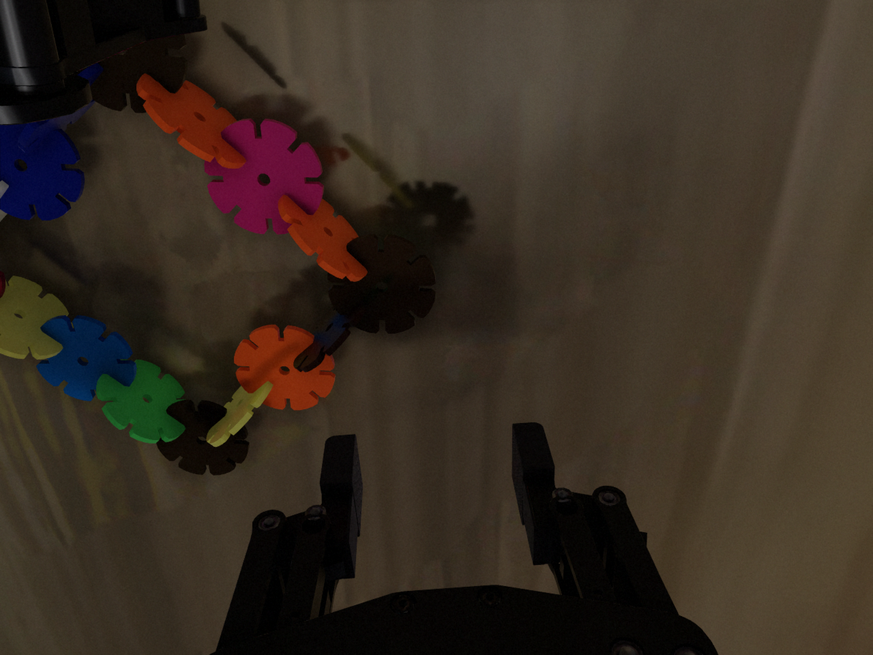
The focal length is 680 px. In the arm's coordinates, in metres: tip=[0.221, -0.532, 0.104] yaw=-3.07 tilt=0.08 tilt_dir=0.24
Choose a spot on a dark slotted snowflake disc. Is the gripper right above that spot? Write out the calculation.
Dark slotted snowflake disc: at (328, 329)
Spot straight below the gripper: (441, 338)
Offset right in the picture ~ -0.034 m
Offset up in the picture ~ 0.013 m
Picture right, in the arm's axes = (cos(yaw), sin(yaw)) = (cos(-3.07), sin(-3.07)) = (-0.997, -0.072)
Picture up, in the arm's axes = (-sin(yaw), cos(yaw)) = (0.072, -0.997)
Move = offset right * picture right + offset up * picture up = -0.034 * (-0.997, -0.072) + 0.013 * (0.072, -0.997) = (0.035, -0.011) m
Target = tip + move = (0.221, -0.532) + (0.035, -0.011) = (0.256, -0.543) m
Distance to move = sqrt(0.035**2 + (-0.011)**2) = 0.037 m
Lined up (within 0.02 m)? 0.037 >= 0.02, so no
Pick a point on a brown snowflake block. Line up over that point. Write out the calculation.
Brown snowflake block: at (402, 296)
Spot straight below the gripper: (441, 338)
Offset right in the picture ~ -0.010 m
Offset up in the picture ~ 0.026 m
Picture right, in the arm's axes = (cos(yaw), sin(yaw)) = (cos(-3.07), sin(-3.07)) = (-0.997, -0.072)
Picture up, in the arm's axes = (-sin(yaw), cos(yaw)) = (0.072, -0.997)
Move = offset right * picture right + offset up * picture up = -0.010 * (-0.997, -0.072) + 0.026 * (0.072, -0.997) = (0.012, -0.025) m
Target = tip + move = (0.221, -0.532) + (0.012, -0.025) = (0.233, -0.557) m
Distance to move = sqrt(0.012**2 + (-0.025)**2) = 0.028 m
Lined up to begin with (within 0.02 m)? 0.028 >= 0.02, so no
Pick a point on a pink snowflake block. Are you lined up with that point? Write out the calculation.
Pink snowflake block: at (305, 160)
Spot straight below the gripper: (441, 338)
Offset right in the picture ~ -0.033 m
Offset up in the picture ~ 0.068 m
Picture right, in the arm's axes = (cos(yaw), sin(yaw)) = (cos(-3.07), sin(-3.07)) = (-0.997, -0.072)
Picture up, in the arm's axes = (-sin(yaw), cos(yaw)) = (0.072, -0.997)
Move = offset right * picture right + offset up * picture up = -0.033 * (-0.997, -0.072) + 0.068 * (0.072, -0.997) = (0.038, -0.065) m
Target = tip + move = (0.221, -0.532) + (0.038, -0.065) = (0.259, -0.597) m
Distance to move = sqrt(0.038**2 + (-0.065)**2) = 0.075 m
Lined up (within 0.02 m)? 0.075 >= 0.02, so no
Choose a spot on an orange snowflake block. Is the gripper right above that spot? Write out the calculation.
Orange snowflake block: at (192, 126)
Spot straight below the gripper: (441, 338)
Offset right in the picture ~ -0.059 m
Offset up in the picture ~ 0.079 m
Picture right, in the arm's axes = (cos(yaw), sin(yaw)) = (cos(-3.07), sin(-3.07)) = (-0.997, -0.072)
Picture up, in the arm's axes = (-sin(yaw), cos(yaw)) = (0.072, -0.997)
Move = offset right * picture right + offset up * picture up = -0.059 * (-0.997, -0.072) + 0.079 * (0.072, -0.997) = (0.065, -0.075) m
Target = tip + move = (0.221, -0.532) + (0.065, -0.075) = (0.286, -0.607) m
Distance to move = sqrt(0.065**2 + (-0.075)**2) = 0.099 m
Lined up (within 0.02 m)? 0.099 >= 0.02, so no
